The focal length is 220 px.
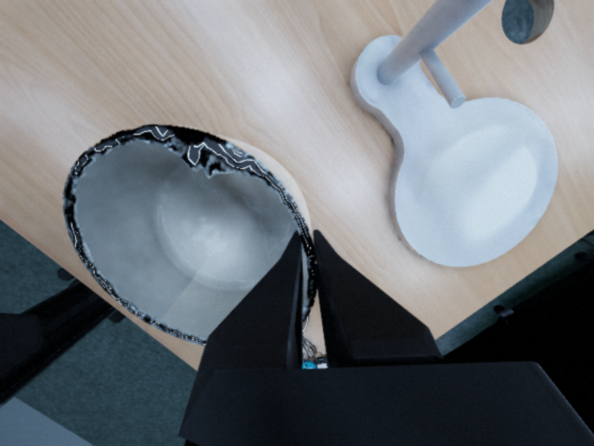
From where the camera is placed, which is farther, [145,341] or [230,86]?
[145,341]

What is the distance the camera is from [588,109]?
224 millimetres

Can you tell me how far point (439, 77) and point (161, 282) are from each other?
222mm

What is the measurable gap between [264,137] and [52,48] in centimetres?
19.3

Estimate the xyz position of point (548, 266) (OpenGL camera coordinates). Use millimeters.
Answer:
(1103, -190, -945)

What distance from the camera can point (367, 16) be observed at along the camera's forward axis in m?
0.193

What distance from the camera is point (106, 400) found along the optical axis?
40.23 inches

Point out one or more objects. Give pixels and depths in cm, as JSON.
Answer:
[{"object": "white peg stand", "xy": [437, 188], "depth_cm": 21.8}]

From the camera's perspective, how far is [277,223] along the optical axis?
0.169m

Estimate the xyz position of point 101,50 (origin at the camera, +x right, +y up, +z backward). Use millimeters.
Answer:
(-171, 151, -188)

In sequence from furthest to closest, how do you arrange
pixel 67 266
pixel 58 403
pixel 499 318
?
pixel 58 403, pixel 499 318, pixel 67 266

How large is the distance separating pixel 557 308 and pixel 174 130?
53.36 inches

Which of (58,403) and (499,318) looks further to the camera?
(58,403)

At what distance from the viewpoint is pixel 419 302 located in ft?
0.883

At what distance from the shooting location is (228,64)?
0.196m

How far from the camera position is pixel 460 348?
39.94 inches

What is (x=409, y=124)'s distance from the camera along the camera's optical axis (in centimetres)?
20.2

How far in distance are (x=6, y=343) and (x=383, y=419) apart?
0.463ft
